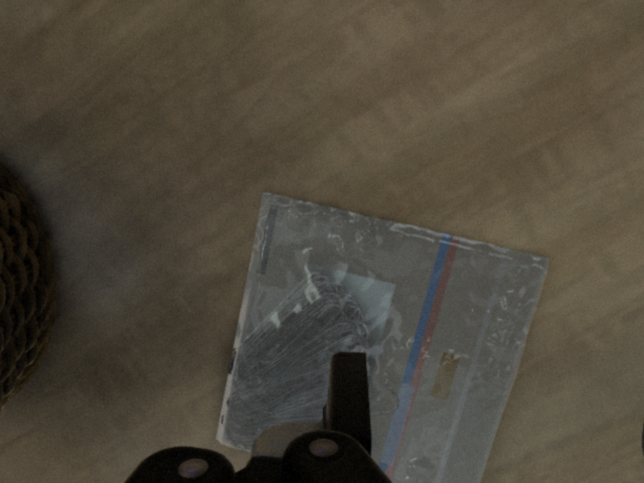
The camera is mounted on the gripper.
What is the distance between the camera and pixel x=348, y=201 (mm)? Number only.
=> 265
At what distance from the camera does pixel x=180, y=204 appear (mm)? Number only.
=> 272
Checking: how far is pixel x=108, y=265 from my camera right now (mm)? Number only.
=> 283
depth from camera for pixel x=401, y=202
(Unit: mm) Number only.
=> 263
